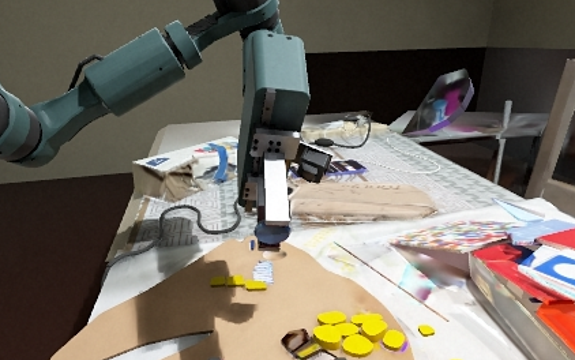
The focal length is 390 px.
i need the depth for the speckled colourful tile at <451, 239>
around 19.6 inches
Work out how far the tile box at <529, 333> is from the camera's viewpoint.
around 14.2 inches
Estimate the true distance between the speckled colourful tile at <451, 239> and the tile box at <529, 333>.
around 6.1 inches
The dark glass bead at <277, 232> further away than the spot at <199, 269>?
no
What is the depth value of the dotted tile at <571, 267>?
around 14.6 inches
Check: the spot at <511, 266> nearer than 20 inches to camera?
yes
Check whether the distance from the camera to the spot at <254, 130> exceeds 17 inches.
no
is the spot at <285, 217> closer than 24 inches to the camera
yes
